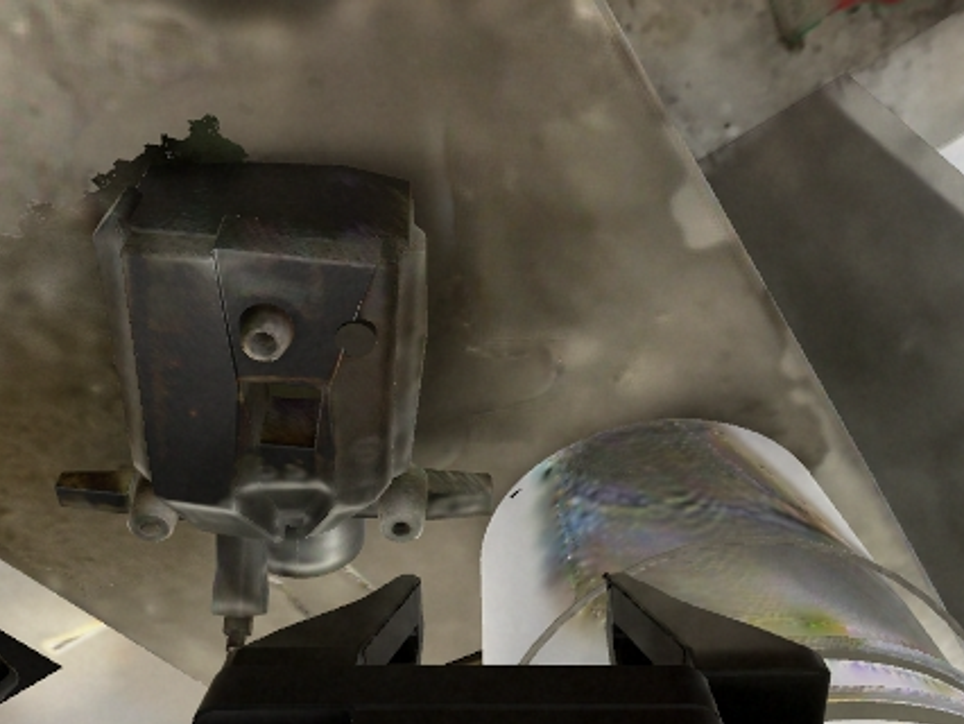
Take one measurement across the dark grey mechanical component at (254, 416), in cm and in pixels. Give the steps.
True size ≈ 15.3 cm
Edge pixels: (186, 165), (299, 578)
Size in pixels = √((299 - 186)² + (578 - 165)²) = 428 px
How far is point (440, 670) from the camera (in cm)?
11.9
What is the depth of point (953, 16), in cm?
107.1
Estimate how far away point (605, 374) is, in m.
0.352
